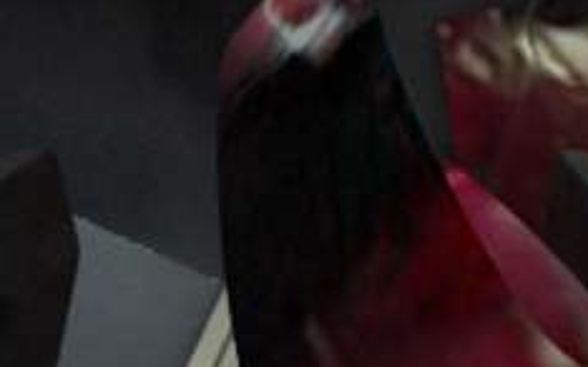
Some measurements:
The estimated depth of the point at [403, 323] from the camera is 61 mm.
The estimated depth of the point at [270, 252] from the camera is 74 mm.
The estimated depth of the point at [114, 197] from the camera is 137 mm.
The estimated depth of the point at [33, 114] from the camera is 136 mm.
